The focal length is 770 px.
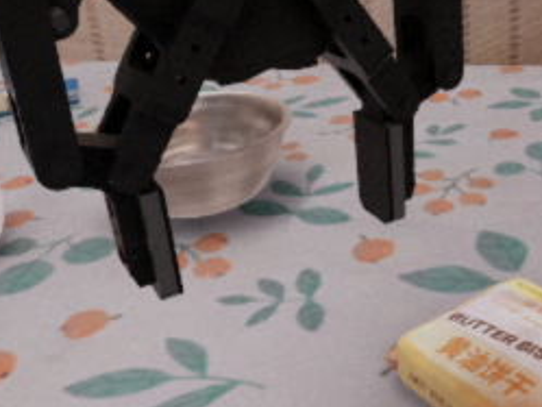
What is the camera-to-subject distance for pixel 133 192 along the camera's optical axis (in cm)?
22.2

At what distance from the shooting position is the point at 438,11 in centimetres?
24.1

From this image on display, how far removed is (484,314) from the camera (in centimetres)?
32.4

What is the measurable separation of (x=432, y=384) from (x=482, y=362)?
0.073 feet

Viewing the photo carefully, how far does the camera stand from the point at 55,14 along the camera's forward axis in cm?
19.7

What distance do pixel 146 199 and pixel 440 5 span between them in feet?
0.360

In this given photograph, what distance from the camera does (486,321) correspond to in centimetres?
31.9

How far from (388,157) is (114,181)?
9.0cm

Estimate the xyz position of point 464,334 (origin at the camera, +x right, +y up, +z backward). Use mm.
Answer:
(81, -54, -313)

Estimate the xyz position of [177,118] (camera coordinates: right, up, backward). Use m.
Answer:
(-0.025, 0.023, -0.215)

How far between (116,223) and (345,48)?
0.084 meters

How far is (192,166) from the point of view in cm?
45.5

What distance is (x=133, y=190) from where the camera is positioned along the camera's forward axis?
8.75 inches

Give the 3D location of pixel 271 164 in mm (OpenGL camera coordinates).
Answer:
(1, 25, -492)

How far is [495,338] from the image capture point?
30.5 centimetres

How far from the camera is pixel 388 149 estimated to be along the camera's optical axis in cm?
25.4

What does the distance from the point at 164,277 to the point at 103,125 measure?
0.048 m
